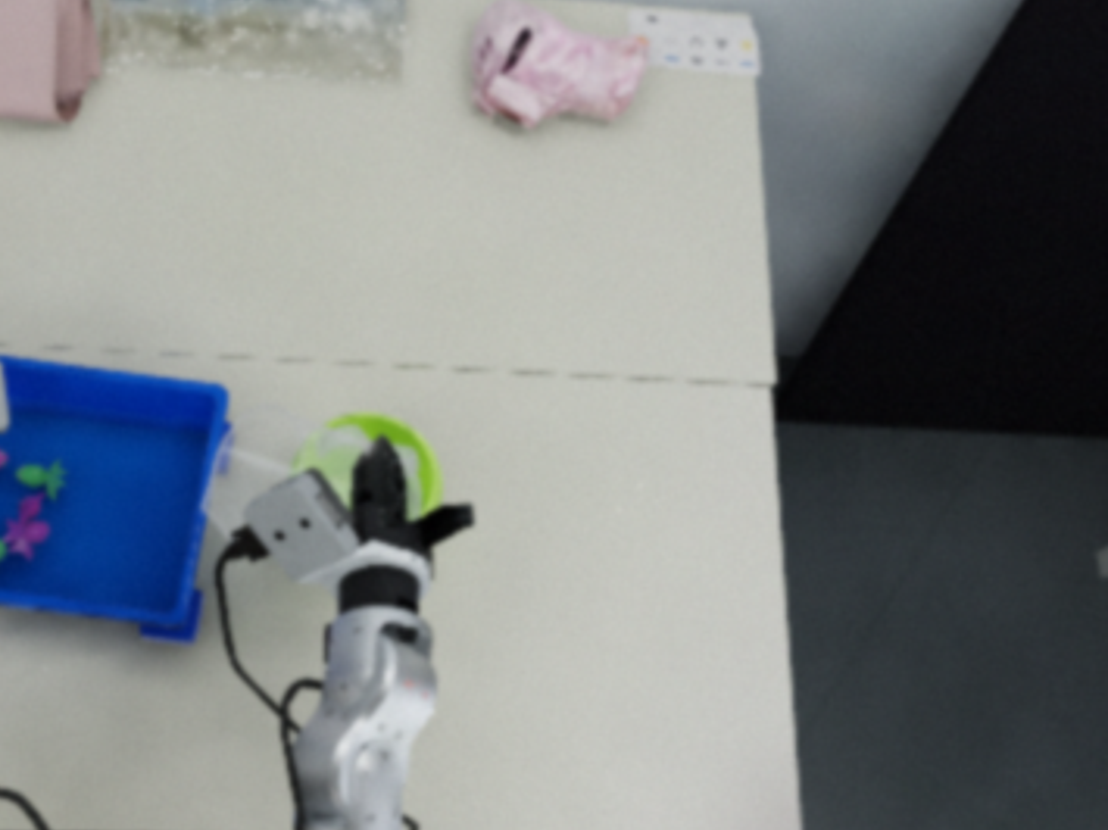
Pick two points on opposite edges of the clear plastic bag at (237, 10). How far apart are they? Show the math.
True size ≈ 30.3 cm
Edges: (93, 10), (421, 10)
Size in the image = 421 - 93 = 328 px
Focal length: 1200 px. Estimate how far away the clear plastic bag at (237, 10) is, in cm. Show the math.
Distance from the camera = focal length × true size / size in the image = 1200 × 30.3 / 328 = 110.9 cm
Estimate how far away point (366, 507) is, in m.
0.716
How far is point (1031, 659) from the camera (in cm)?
184.0
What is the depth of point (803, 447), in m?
1.912
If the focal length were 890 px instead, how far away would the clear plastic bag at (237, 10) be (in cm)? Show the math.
Distance from the camera = focal length × true size / size in the image = 890 × 30.3 / 328 = 82.2 cm
